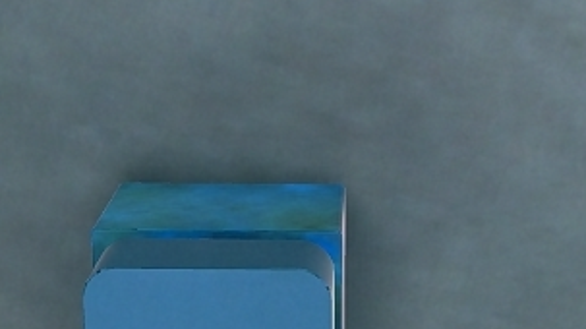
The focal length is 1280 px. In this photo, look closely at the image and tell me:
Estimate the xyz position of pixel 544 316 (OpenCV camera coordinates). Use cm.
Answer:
(7.1, 4.3, 35.9)

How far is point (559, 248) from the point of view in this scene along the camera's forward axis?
353 mm

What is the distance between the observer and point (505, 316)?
0.360 m

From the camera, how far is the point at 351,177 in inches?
13.79

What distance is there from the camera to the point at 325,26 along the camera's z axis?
1.110 ft

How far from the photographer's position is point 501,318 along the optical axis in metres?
0.360

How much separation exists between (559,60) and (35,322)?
164mm

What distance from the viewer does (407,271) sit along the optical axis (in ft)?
1.173

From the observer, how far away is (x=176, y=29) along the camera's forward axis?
341mm

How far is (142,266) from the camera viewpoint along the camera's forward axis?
0.300m

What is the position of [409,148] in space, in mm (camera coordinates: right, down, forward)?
(32, -4, 347)

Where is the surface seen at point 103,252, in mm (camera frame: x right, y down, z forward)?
(-47, 22, 319)

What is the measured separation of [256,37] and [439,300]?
0.297ft

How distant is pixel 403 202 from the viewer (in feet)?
1.154
